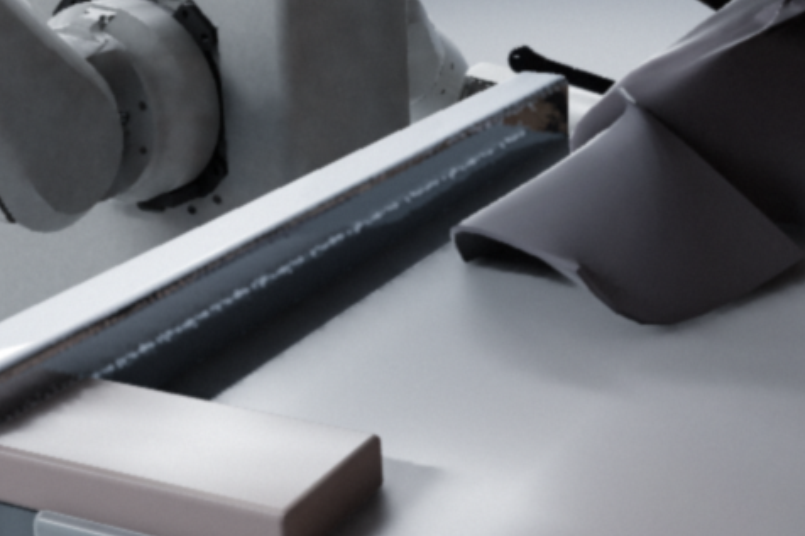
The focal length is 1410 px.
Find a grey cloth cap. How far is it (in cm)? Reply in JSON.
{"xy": [648, 224], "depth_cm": 58.3}
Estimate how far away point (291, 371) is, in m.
0.533
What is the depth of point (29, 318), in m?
0.490
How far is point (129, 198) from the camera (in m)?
1.079
